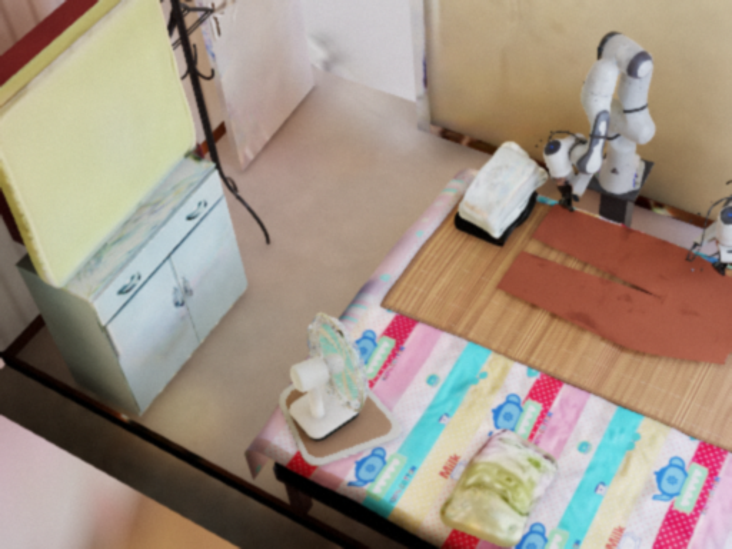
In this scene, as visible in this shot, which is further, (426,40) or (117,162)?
(426,40)

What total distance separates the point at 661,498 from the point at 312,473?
45.23 inches

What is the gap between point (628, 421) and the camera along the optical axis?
149.06 inches

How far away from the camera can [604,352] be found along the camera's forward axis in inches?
156.73

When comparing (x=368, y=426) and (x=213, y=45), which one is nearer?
(x=368, y=426)

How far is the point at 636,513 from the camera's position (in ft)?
11.66

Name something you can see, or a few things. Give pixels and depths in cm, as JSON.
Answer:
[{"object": "small green floral cushion", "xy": [483, 495], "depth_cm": 355.1}, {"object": "brown striped bamboo mat", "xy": [496, 322], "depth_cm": 410.1}, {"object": "folded white sweatshirt", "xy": [508, 188], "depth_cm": 425.8}, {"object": "brown trousers", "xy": [698, 326], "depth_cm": 399.3}]

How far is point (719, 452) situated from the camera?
3670 millimetres

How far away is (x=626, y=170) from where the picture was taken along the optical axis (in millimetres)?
4365

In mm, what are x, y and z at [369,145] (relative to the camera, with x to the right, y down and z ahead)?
(18, -648, 5554)

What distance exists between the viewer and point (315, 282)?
501.3 centimetres

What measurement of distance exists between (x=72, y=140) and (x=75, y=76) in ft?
0.75

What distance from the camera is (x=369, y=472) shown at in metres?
3.73

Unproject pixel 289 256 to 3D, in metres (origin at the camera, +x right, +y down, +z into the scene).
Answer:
(-0.354, -0.083, 5.125)

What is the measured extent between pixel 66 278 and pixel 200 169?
27.79 inches

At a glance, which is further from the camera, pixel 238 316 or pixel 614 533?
pixel 238 316

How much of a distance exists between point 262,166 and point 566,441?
239.3 centimetres

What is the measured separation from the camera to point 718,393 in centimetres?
381.6
